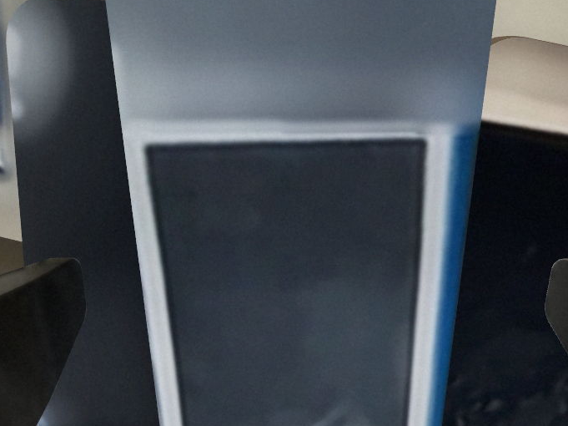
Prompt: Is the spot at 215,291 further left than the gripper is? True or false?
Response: true

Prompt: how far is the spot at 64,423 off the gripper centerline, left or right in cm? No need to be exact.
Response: 6 centimeters to the left

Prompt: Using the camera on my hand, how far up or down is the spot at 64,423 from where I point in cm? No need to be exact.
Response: 5 centimeters down

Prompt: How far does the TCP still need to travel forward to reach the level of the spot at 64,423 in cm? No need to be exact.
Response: 2 centimeters

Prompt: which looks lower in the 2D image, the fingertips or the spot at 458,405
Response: the spot at 458,405

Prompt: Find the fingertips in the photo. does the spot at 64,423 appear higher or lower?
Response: lower

